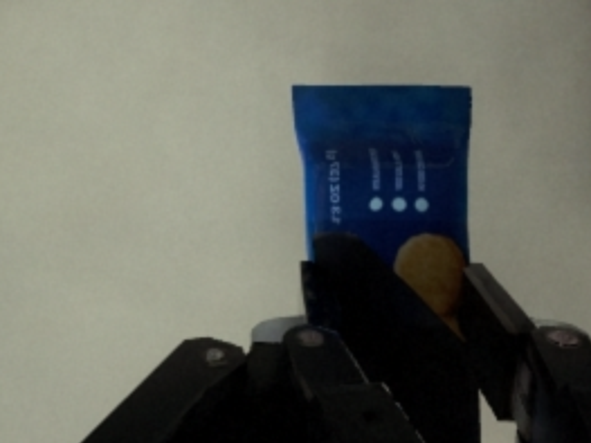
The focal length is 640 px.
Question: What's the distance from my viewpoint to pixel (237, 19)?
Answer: 254 millimeters.

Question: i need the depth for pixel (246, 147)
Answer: 262 millimeters.

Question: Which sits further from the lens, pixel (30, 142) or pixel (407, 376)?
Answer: Pixel (30, 142).

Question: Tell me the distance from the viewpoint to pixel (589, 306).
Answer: 274 millimeters.

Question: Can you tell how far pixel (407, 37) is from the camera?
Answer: 256 millimeters.

